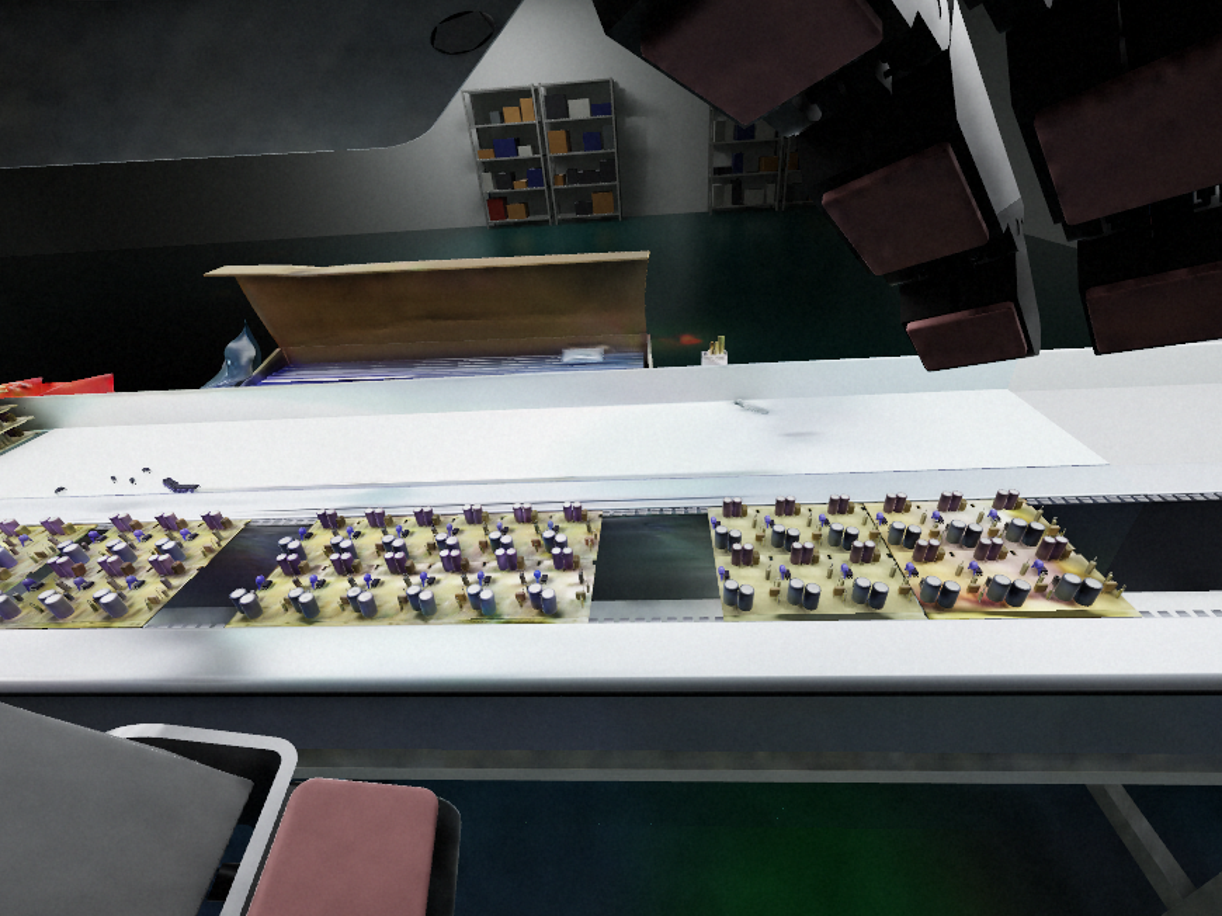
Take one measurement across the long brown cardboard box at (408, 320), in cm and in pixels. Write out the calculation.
Physical span: about 61.0 cm
Endpoints: (264, 325), (644, 312)
Span in the image = sqrt((644 - 264)^2 + (325 - 312)^2) = 380 px
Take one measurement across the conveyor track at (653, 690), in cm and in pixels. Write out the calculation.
Physical span: about 9.4 cm
Endpoints: (653, 622), (653, 750)
Span in the image = 750 - 622 = 128 px
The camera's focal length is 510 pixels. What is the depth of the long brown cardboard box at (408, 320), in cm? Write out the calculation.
Depth = focal length * physical span / span in the image = 510 * 61.0 / 380 = 81.9 cm
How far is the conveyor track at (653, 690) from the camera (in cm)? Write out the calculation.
Depth = focal length * physical span / span in the image = 510 * 9.4 / 128 = 37.5 cm
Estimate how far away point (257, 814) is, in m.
0.082
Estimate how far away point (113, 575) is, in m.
0.492
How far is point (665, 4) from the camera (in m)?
0.067
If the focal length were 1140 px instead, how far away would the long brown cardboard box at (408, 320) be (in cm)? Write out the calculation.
Depth = focal length * physical span / span in the image = 1140 * 61.0 / 380 = 183.0 cm
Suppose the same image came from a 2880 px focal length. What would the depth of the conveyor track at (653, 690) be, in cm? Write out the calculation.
Depth = focal length * physical span / span in the image = 2880 * 9.4 / 128 = 211.5 cm
